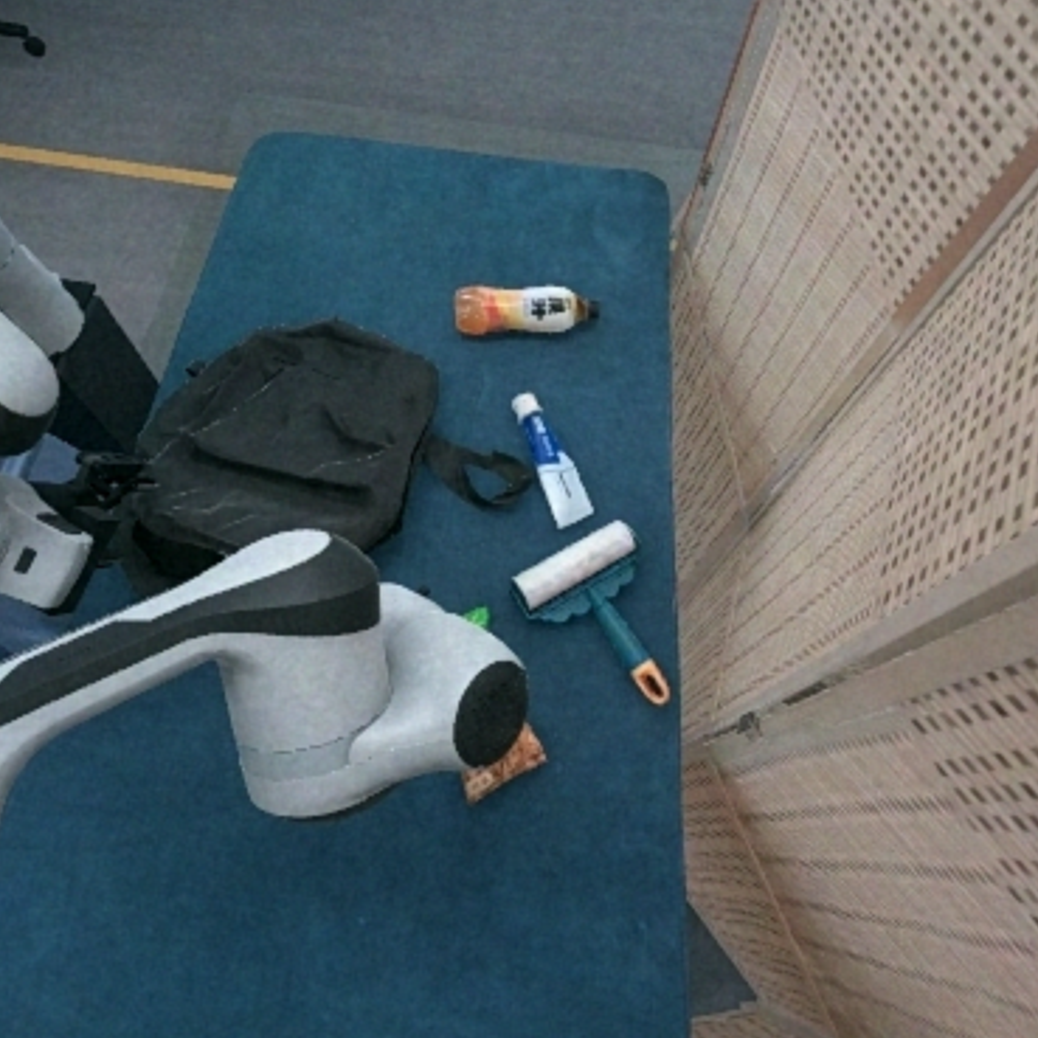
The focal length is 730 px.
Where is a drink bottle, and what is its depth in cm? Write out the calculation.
Location: (541, 316)
Endpoints: (456, 310), (587, 310)
Size in pixels = 587 − 456 = 131 px
Real size ≈ 19.1 cm
Distance = focal length × real size ÷ size in pixels = 730 × 19.1 ÷ 131 = 106.4 cm
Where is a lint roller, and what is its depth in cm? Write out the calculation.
Location: (623, 541)
Endpoints: (564, 548), (647, 697)
Size in pixels = √((647 − 564)² + (697 − 548)²) = 171 px
Real size ≈ 20.3 cm
Distance = focal length × real size ÷ size in pixels = 730 × 20.3 ÷ 171 = 86.7 cm
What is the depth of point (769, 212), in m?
1.016
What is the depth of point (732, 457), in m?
1.280
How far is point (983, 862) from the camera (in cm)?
55.9
